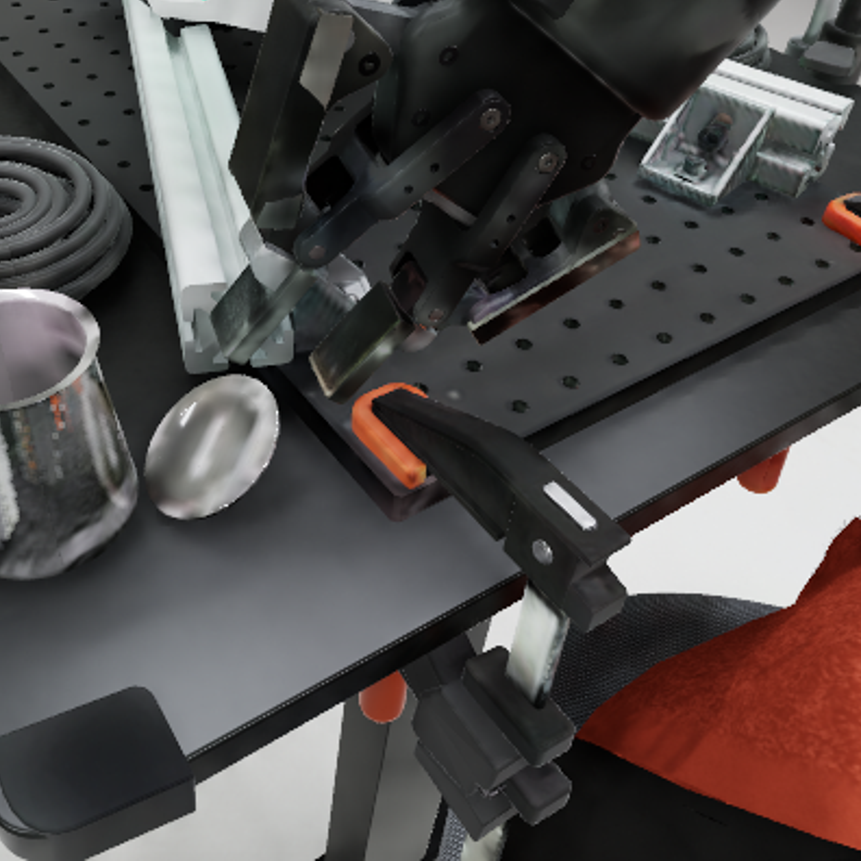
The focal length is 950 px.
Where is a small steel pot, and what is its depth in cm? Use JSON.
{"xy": [9, 501], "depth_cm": 26.8}
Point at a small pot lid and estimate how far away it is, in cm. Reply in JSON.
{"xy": [240, 425], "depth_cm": 31.4}
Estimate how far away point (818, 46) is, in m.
0.581
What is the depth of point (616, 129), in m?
0.267
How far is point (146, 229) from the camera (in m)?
0.426
